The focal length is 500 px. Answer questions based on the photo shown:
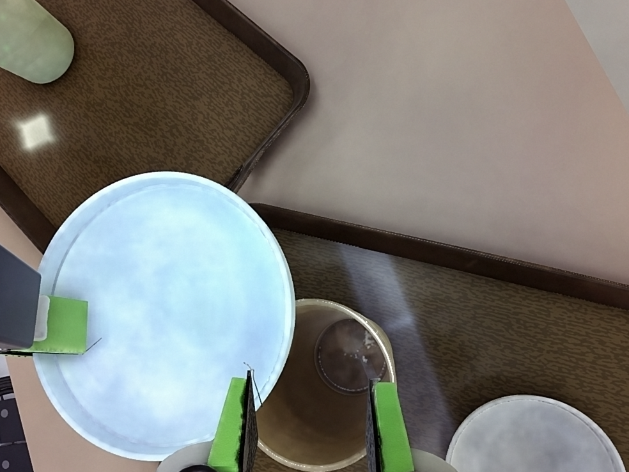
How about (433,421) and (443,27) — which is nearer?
(433,421)

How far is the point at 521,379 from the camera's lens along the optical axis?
1.272 feet

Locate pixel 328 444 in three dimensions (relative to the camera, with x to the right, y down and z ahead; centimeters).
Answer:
(0.8, 12.0, 28.8)

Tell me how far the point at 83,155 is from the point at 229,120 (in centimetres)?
15.4

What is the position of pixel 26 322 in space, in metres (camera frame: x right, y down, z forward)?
(-0.095, 0.029, 0.166)

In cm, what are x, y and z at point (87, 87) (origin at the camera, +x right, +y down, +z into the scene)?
(-22.8, -14.9, 50.6)

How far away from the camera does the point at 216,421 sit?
0.685 feet

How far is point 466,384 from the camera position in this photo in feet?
1.298

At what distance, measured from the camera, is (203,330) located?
24.8 cm

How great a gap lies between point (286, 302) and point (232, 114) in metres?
0.318

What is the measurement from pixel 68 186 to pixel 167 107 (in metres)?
0.126

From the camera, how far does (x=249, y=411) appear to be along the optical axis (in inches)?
5.75

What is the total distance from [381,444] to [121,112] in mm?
458

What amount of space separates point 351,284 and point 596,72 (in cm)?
26.5

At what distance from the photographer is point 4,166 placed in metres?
0.514

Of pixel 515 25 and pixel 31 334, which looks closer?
pixel 31 334

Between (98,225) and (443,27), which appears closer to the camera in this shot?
(98,225)

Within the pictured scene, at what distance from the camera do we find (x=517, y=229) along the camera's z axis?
1.332 feet

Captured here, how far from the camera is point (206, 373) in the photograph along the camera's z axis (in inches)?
9.39

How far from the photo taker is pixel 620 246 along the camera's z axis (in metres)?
0.388

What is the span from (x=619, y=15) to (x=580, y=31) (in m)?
1.098

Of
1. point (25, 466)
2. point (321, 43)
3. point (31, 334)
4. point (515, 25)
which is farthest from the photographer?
point (25, 466)

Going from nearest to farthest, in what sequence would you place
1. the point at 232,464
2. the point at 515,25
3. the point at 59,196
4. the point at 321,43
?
the point at 232,464 → the point at 515,25 → the point at 321,43 → the point at 59,196
